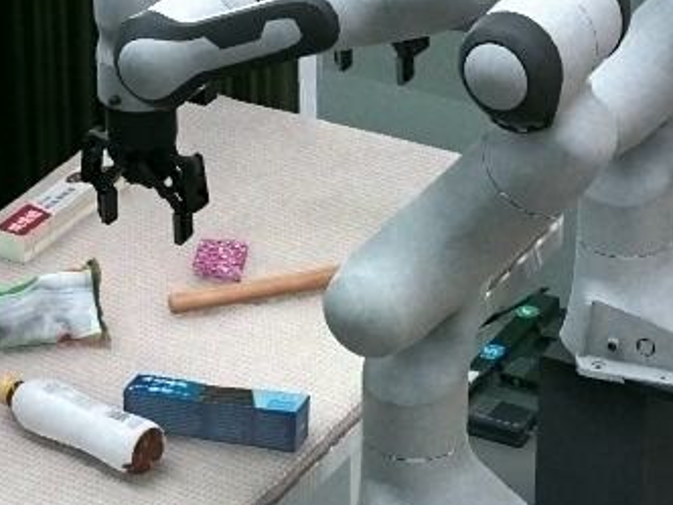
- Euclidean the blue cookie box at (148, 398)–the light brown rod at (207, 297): 1 ft
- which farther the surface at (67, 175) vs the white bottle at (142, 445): the surface at (67, 175)
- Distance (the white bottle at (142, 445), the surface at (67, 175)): 2 ft
